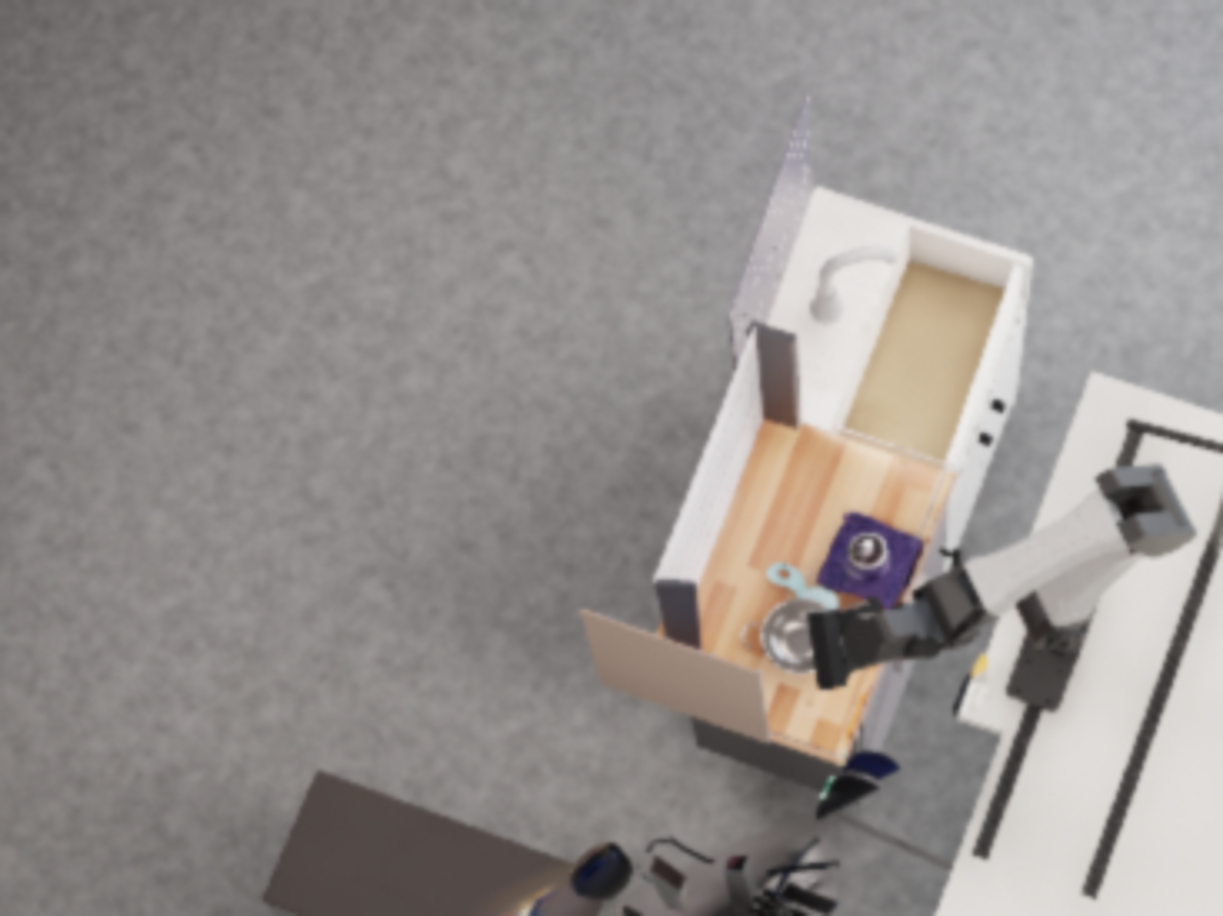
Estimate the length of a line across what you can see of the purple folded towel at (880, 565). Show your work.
True size ≈ 10.8 cm
Opposite edges: (830, 544), (909, 577)
Size in the image = √((909 - 830)² + (577 - 544)²) = 86 px
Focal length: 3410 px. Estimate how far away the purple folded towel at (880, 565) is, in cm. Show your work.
Distance from the camera = focal length × true size / size in the image = 3410 × 10.8 / 86 = 428.2 cm
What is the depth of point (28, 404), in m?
5.003
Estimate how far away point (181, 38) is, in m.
5.156
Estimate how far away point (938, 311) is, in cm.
449.6
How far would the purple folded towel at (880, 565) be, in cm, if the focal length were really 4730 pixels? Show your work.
Distance from the camera = focal length × true size / size in the image = 4730 × 10.8 / 86 = 594.0 cm
